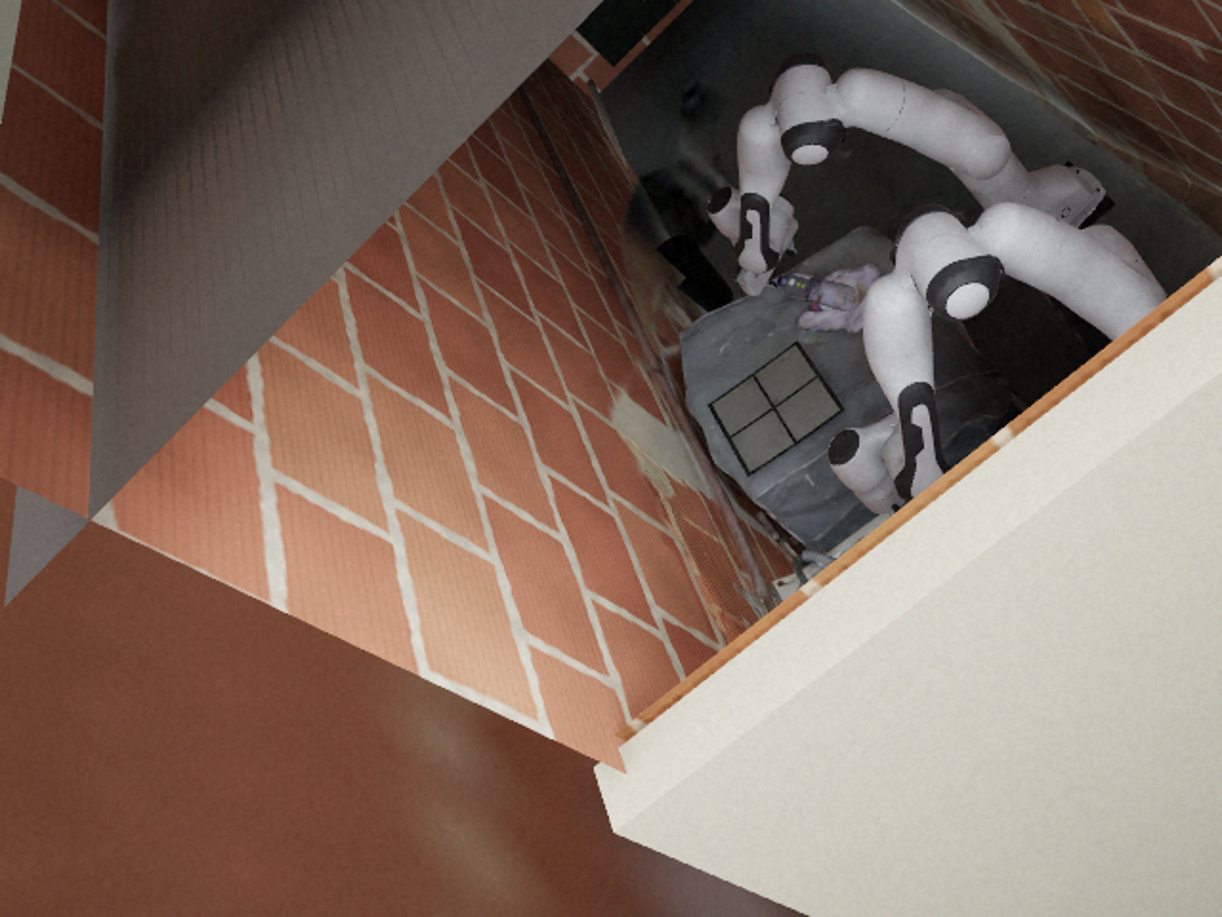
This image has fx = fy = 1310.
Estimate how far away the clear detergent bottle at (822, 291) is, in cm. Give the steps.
Physical size ≈ 18.9 cm
Endpoints: (781, 281), (855, 300)
Size in pixels = √((855 − 781)² + (300 − 281)²) = 76 px
Depth = focal length × physical size ÷ size in pixels = 1310 × 18.9 ÷ 76 = 325.8 cm
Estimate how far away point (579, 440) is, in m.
2.542
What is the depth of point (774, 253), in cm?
278.3
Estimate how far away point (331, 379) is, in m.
1.861
